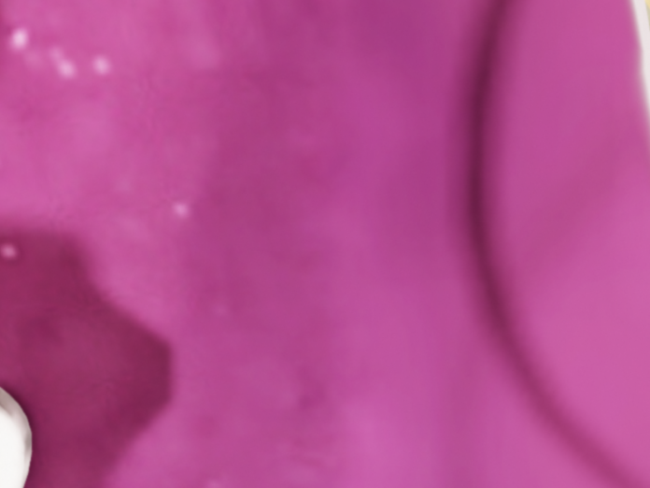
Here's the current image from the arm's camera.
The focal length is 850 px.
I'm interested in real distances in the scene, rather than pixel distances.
The distance from point column 4, row 446 to point column 2, row 397 is 0.01 m.
The distance from point column 7, row 419 to point column 21, row 456 is 0.01 m.
As far as I can tell, point column 7, row 419 is 0.16 m from the camera.
From the lens, point column 4, row 446 is about 0.17 m away.
Point column 2, row 397 lies at roughly 0.17 m from the camera.
The camera's distance to point column 12, row 437 comes out to 0.17 m.
As far as I can tell, point column 2, row 394 is 0.17 m from the camera.
